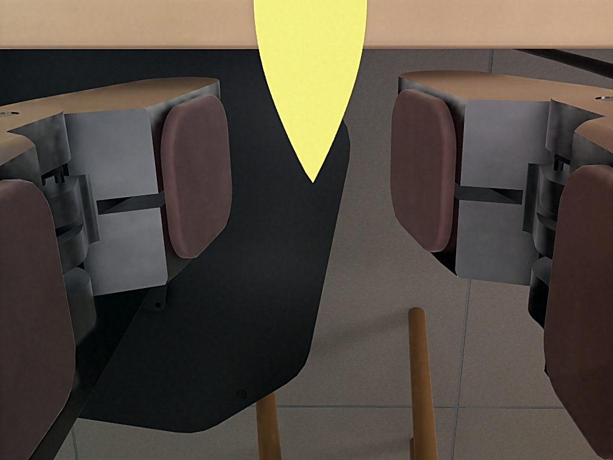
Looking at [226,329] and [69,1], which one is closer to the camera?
[69,1]

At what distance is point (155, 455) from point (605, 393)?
1.144 meters

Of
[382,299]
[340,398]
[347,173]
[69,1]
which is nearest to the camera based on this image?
[69,1]

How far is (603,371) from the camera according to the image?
65 millimetres

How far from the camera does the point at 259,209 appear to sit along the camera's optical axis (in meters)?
0.667

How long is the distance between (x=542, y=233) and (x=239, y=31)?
0.279 feet

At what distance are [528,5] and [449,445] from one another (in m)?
1.056

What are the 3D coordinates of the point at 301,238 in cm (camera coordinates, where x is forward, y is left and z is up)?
(67.8, 0.6, -0.9)

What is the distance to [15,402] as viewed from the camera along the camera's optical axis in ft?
0.217

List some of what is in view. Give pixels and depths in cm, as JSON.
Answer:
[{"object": "yellow petal", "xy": [328, 40], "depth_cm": 14.5}]

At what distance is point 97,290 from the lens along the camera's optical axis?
4.40 inches

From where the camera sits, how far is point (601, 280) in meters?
0.064

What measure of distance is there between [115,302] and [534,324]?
2.363 ft

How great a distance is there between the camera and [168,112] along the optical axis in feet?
0.368

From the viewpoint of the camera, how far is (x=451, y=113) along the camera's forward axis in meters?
0.110

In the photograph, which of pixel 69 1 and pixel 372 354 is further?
pixel 372 354

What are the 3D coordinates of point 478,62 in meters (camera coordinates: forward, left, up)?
(0.862, -0.240, 0.233)

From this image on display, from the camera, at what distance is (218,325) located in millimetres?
716
